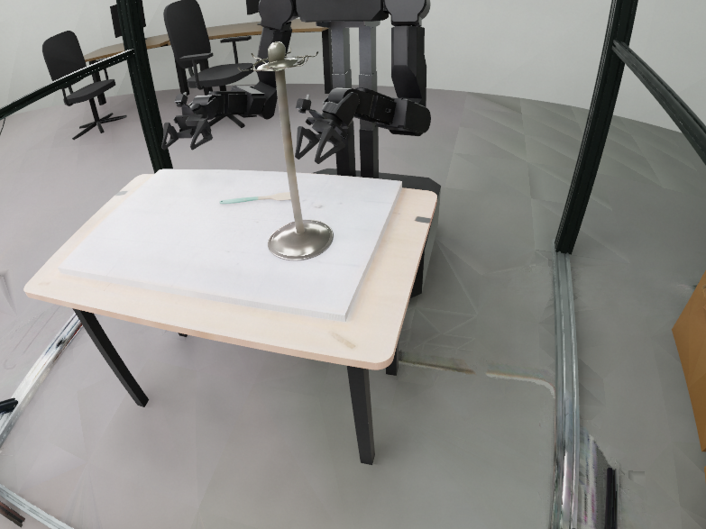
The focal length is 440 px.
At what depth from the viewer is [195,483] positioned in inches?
45.54

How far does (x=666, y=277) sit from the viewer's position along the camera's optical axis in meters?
1.675

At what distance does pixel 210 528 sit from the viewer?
104.4 cm

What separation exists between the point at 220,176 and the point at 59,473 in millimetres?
1143

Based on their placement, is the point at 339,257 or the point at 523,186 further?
the point at 523,186

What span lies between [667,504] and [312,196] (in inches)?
53.72

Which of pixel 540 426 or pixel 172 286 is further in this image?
pixel 540 426

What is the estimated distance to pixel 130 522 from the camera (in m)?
1.053

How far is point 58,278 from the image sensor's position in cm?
99.0

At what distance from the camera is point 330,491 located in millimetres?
1120

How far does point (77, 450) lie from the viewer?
1246 millimetres

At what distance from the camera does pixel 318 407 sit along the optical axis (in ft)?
4.411

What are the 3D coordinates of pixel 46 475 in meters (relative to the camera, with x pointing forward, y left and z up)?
(1.162, 1.100, -0.688)

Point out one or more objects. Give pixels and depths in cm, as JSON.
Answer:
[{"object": "steel utensil stand", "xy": [300, 241], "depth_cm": 95.1}]

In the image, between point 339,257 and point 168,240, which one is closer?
point 339,257

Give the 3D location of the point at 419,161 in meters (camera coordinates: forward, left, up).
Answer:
(2.603, -0.393, 0.626)

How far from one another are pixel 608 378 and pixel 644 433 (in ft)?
0.809

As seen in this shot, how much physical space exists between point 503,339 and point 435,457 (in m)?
0.532
